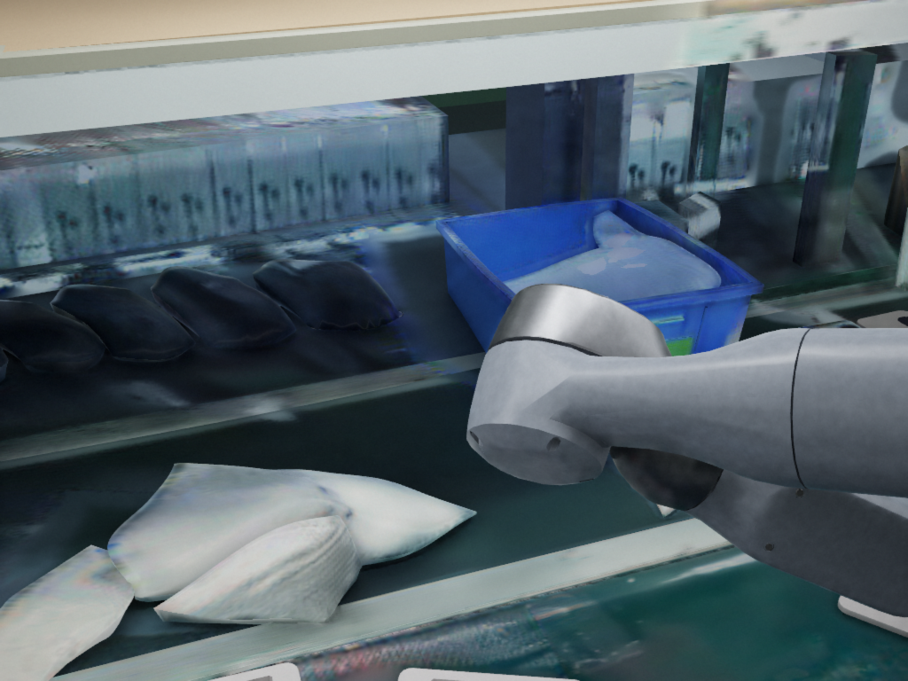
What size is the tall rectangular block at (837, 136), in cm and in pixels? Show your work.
Real size ≈ 34.5 cm
Opposite edges: (816, 264), (852, 51)
Size in the image = √((852 - 816)² + (264 - 51)²) = 216 px
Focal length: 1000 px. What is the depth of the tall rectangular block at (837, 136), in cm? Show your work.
Depth = focal length · real size / size in the image = 1000 · 34.5 / 216 = 159.7 cm
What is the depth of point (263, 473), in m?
1.013
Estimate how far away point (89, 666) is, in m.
0.894
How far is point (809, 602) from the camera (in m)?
0.949
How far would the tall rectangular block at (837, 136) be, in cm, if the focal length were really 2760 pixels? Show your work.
Depth = focal length · real size / size in the image = 2760 · 34.5 / 216 = 440.8 cm
